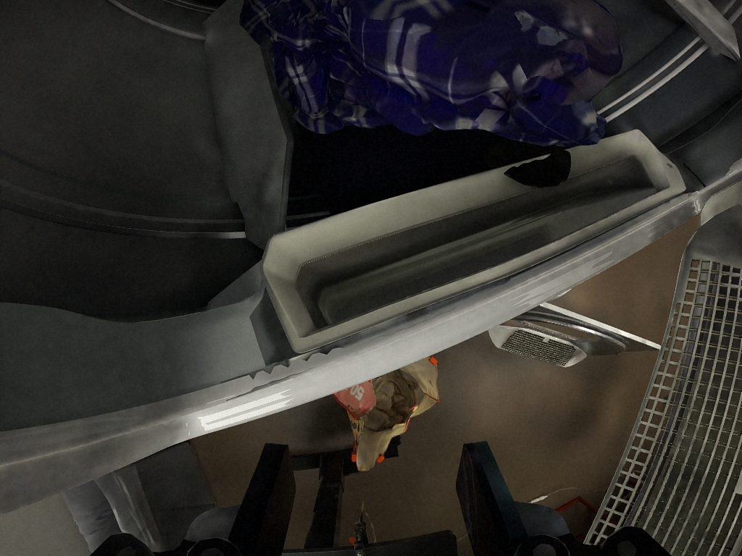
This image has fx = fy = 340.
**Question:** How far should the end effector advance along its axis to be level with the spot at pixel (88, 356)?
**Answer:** Around 0.8 inches to go.

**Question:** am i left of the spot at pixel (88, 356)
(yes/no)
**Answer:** no

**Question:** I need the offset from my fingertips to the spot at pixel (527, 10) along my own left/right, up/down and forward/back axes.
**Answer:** Go 4.0 inches right, 8.3 inches up and 4.5 inches forward.

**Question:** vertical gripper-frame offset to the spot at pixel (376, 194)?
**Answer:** The spot at pixel (376, 194) is 3.2 inches up.

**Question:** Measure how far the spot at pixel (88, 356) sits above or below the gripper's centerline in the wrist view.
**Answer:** You need 0.7 inches up.

